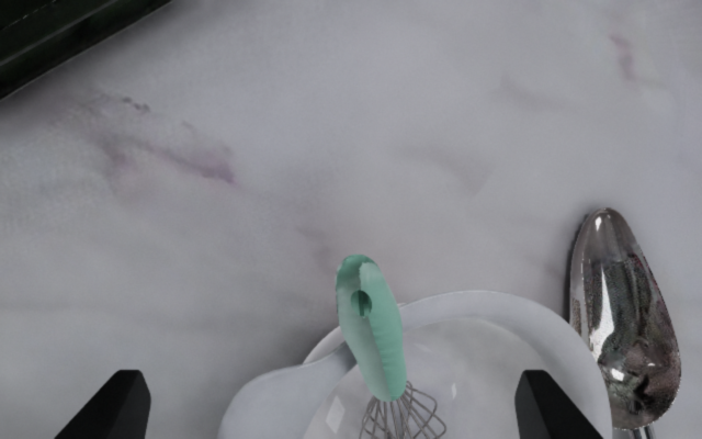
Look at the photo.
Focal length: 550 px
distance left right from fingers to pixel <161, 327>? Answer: Left 122 mm.
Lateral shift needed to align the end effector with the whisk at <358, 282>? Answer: Right 6 mm.
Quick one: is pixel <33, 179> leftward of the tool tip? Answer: Yes.
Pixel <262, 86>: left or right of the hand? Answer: Left.
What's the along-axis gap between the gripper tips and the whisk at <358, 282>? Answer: 67 mm.
